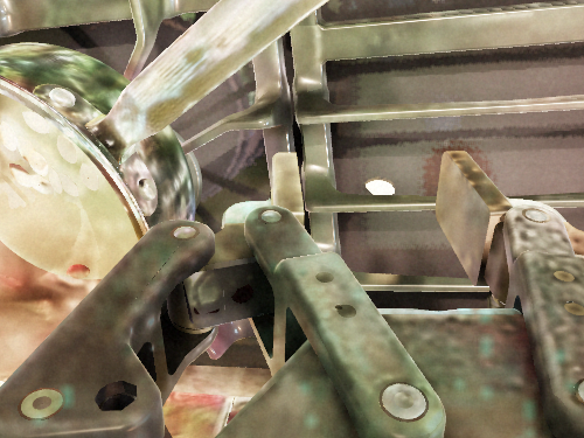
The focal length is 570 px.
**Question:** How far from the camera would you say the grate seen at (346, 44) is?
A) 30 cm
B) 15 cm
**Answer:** A

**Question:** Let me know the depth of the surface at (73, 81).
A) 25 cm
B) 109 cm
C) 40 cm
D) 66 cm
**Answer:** A

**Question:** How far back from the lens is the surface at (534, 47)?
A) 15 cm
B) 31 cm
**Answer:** B

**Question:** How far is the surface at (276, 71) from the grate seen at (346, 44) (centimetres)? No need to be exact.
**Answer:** 4 cm

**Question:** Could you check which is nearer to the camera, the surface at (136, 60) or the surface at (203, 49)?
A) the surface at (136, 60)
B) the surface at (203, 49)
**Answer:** B

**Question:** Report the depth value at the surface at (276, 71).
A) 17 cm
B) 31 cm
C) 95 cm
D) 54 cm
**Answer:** B

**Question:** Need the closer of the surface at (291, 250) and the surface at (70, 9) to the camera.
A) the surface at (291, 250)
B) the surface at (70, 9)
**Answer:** A

